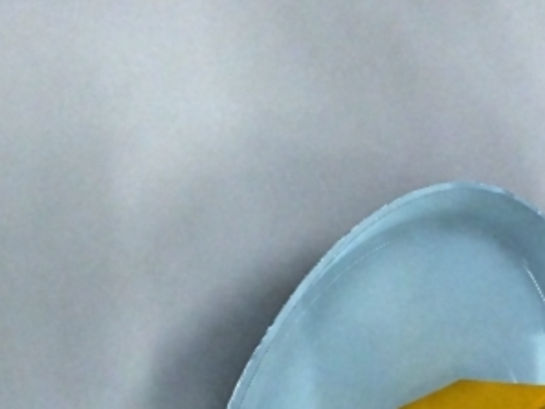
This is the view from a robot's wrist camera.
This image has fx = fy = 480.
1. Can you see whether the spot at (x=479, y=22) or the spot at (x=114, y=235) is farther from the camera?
The spot at (x=479, y=22).
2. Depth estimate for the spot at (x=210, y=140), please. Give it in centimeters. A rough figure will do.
Depth: 14 cm.
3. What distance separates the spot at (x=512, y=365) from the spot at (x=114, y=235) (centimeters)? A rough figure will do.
Estimated: 15 cm.
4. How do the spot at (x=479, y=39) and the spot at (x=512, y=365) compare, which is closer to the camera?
The spot at (x=512, y=365) is closer to the camera.
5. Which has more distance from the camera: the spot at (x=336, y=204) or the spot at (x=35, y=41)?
Probably the spot at (x=336, y=204).
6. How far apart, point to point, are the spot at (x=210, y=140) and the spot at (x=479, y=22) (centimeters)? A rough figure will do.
Roughly 18 cm.
